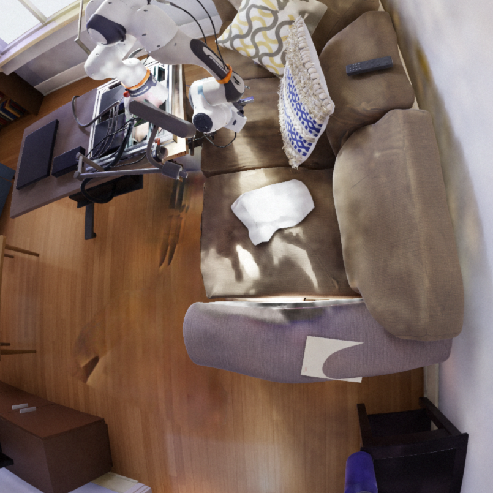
Operator: Determine whether the whitish flat panel @ (319, 350) or the blue-purple bottle @ (364, 482) is closer to the camera.
A) the blue-purple bottle
B) the whitish flat panel
Robot: A
Operator: Judging by the image, how wide do you think the white cloth @ (279, 212) is?
A) 10 cm
B) 20 cm
Robot: B
Operator: Guess how far the dark grey remote @ (369, 63) is from the lens.
A) 160 cm
B) 97 cm
Robot: B
Operator: Quick question, how long is the white cloth @ (279, 212)?
A) 63 cm
B) 30 cm
Robot: B
